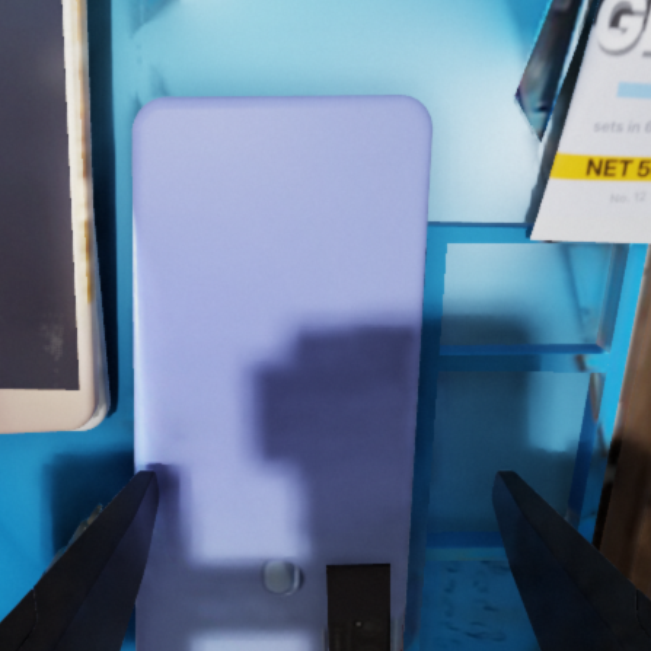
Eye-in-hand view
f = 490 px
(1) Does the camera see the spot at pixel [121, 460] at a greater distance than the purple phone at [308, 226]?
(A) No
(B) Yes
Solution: (B) Yes
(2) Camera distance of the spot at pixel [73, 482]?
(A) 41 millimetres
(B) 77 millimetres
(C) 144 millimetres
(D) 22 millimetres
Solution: (C) 144 millimetres
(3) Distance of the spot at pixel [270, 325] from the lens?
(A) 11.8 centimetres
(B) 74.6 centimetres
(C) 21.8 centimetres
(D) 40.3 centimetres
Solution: (A) 11.8 centimetres
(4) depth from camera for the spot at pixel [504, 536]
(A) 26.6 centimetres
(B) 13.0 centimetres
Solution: (B) 13.0 centimetres
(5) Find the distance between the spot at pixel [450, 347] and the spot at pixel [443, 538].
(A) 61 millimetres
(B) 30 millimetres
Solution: (A) 61 millimetres
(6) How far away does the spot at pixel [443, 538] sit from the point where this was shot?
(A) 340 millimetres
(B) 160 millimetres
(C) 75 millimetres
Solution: (B) 160 millimetres
